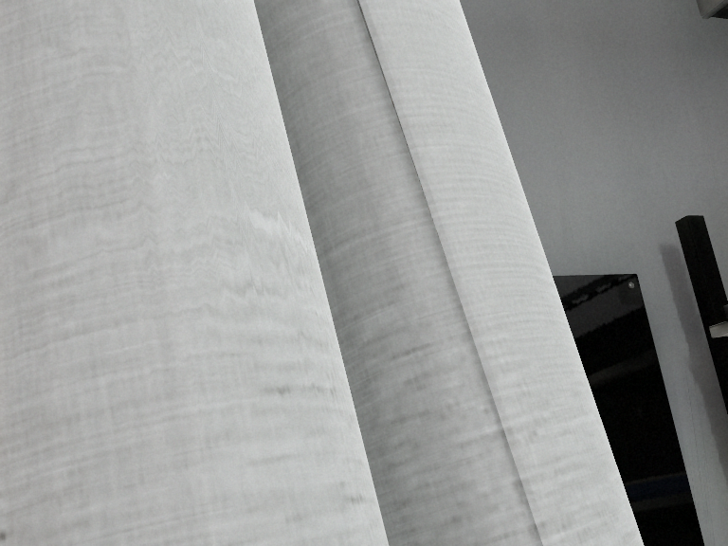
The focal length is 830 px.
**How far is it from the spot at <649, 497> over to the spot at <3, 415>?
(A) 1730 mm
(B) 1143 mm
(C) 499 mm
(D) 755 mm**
A

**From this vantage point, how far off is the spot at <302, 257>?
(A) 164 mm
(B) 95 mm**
A

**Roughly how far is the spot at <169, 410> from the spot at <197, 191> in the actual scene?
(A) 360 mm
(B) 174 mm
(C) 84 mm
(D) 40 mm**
D

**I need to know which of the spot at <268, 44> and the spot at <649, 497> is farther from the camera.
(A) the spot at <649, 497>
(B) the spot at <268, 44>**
A

